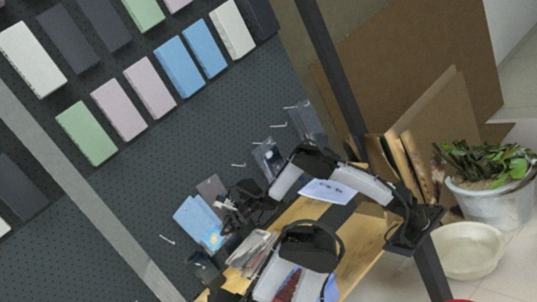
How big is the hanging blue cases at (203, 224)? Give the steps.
True size ≈ 21.5 cm
Opposite edges: (182, 203), (223, 244)
Size in the image = √((223 - 182)² + (244 - 203)²) = 58 px
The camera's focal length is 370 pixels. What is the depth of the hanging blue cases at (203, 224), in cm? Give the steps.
Distance from the camera = focal length · true size / size in the image = 370 · 21.5 / 58 = 137.2 cm
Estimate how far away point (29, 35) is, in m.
0.977
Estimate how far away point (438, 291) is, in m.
1.268
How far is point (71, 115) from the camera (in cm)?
106.8
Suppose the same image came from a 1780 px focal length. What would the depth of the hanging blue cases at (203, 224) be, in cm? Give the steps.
Distance from the camera = focal length · true size / size in the image = 1780 · 21.5 / 58 = 659.8 cm
